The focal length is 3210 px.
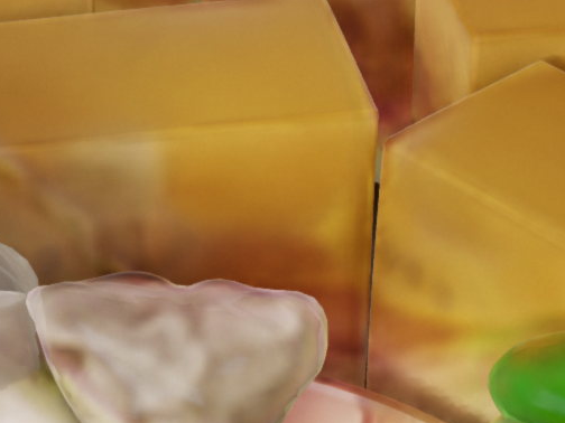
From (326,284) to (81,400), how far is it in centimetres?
10.2

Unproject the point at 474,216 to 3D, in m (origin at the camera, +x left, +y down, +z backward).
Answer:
(-0.036, 0.001, -0.602)

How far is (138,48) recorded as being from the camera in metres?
0.634

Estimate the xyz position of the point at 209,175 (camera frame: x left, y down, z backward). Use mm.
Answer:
(14, -7, -617)

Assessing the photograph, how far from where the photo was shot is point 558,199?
23.62 inches

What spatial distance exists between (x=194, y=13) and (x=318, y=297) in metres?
0.063

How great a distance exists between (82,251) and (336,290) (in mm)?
56

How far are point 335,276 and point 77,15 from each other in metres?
0.074

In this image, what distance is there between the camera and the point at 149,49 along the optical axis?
63.4cm

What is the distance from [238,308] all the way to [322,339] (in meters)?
0.015

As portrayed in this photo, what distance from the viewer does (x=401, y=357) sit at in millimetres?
633

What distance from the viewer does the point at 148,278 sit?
56.0cm

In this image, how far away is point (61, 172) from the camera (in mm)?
605

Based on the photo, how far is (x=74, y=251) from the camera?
2.021 feet

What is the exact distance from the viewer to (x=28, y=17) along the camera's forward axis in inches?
26.04

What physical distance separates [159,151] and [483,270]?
6.5cm

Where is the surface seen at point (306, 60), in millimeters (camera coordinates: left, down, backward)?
(-5, -30, -635)

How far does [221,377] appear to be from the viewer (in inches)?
21.31
